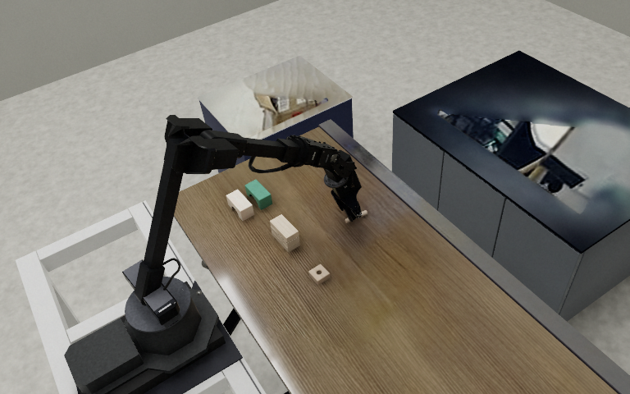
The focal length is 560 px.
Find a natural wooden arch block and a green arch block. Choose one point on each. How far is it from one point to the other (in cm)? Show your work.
Natural wooden arch block: at (246, 211), depth ≈ 112.3 cm
Green arch block: at (261, 194), depth ≈ 114.1 cm
Gap in the image plane ≈ 4.3 cm
Depth gap = 114.1 − 112.3 = 1.8 cm
Distance = √(gap in the image plane² + depth gap²) = √(4.3² + 1.8²) = 4.7 cm
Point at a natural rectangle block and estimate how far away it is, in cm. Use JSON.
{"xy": [285, 228], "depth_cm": 105.2}
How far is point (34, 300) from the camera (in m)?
1.023
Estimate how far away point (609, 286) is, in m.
1.730
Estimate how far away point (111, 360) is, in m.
0.856
